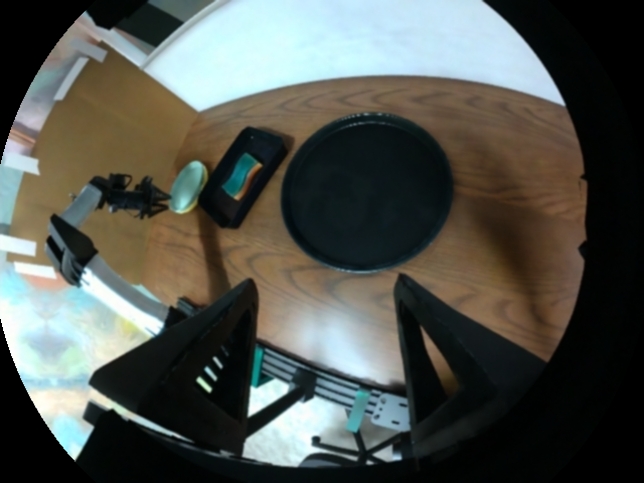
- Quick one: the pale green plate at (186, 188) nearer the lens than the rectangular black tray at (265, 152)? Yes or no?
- No
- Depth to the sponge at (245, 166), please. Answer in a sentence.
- The sponge at (245, 166) sits 55.3 centimeters from the camera.
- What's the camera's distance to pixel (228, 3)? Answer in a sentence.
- The depth at pixel (228, 3) is 30.4 centimeters.
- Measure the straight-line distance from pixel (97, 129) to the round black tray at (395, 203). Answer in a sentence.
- Taking depth into account, pixel (97, 129) and the round black tray at (395, 203) are 98.4 centimeters apart.
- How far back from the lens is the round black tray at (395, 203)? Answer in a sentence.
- The distance from the camera to the round black tray at (395, 203) comes out to 41.7 centimeters.
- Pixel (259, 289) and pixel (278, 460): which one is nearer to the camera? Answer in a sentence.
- Of the two, pixel (259, 289) and pixel (278, 460), the one nearest the camera is pixel (259, 289).
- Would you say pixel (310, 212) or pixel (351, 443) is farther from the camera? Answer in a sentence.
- Of the pair pixel (310, 212) and pixel (351, 443), the one farther out is pixel (351, 443).
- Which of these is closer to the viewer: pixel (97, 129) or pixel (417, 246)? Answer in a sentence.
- Of the two, pixel (97, 129) and pixel (417, 246), the one nearest the camera is pixel (417, 246).
